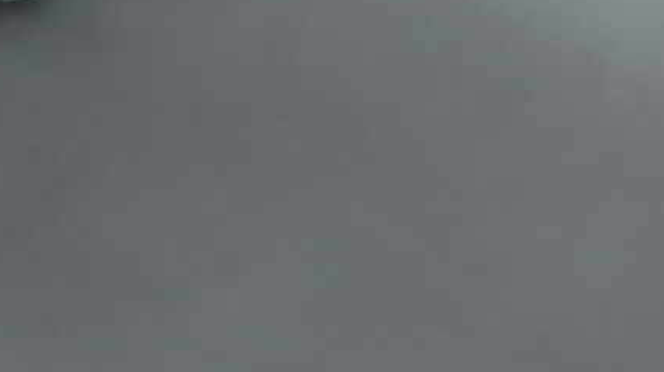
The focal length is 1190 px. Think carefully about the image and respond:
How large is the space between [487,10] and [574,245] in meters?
0.091

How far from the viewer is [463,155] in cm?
33.1

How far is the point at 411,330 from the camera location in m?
0.282

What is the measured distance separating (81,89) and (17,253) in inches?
2.15

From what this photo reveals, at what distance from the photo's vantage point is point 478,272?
0.304m

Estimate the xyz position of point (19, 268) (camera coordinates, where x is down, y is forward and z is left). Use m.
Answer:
(0.018, 0.246, 0.066)

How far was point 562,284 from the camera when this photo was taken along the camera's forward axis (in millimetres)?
314

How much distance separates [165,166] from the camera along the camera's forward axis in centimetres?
28.2

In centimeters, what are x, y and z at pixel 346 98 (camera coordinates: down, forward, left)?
(-2.4, 32.6, -0.4)

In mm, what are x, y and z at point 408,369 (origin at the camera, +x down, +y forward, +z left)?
(41, 274, -17)

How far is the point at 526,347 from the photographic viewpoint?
0.294 meters

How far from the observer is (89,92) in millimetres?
287

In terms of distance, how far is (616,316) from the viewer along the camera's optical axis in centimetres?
31.5

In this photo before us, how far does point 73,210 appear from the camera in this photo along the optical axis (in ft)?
0.859
